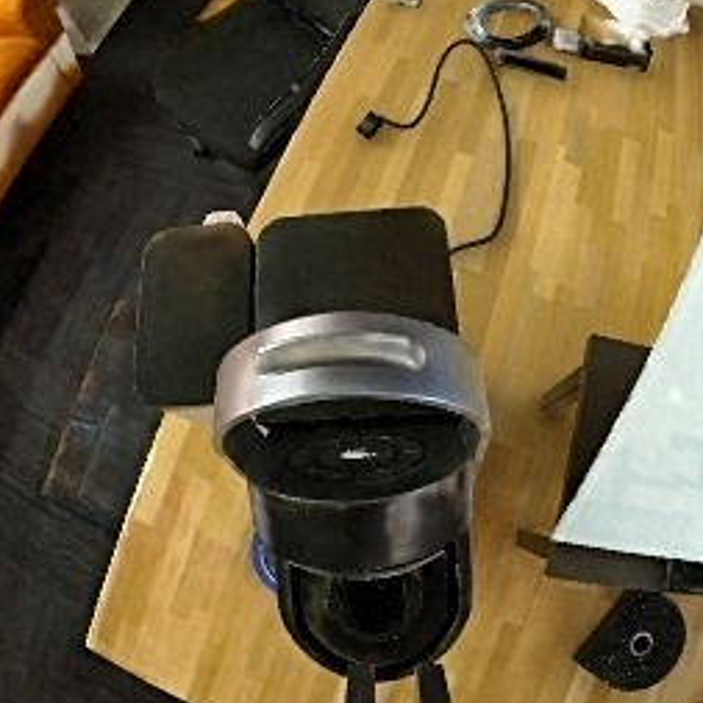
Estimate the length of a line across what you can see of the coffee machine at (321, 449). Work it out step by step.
Physical size ≈ 12.0 cm
Opposite edges: (222, 458), (488, 436)
Apparent size = √((488 − 222)² + (458 − 436)²) = 267 px
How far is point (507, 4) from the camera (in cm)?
77.6
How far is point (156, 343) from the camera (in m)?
0.316
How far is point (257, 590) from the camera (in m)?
0.558
